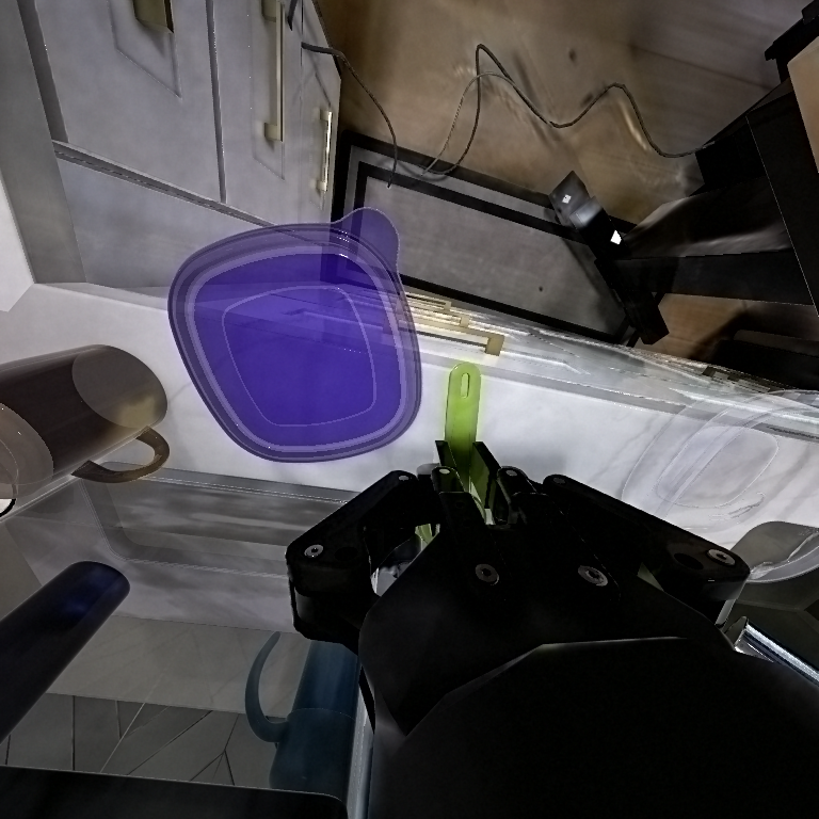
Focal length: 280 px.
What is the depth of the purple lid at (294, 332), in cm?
20.1
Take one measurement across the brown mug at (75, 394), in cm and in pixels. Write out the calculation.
True span ≈ 8.9 cm
Edge pixels: (68, 348), (88, 479)
Span in the image = √((88 − 68)² + (479 − 348)²) = 133 px
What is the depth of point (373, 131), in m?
0.86
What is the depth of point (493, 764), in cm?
3.0
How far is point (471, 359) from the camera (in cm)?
29.0
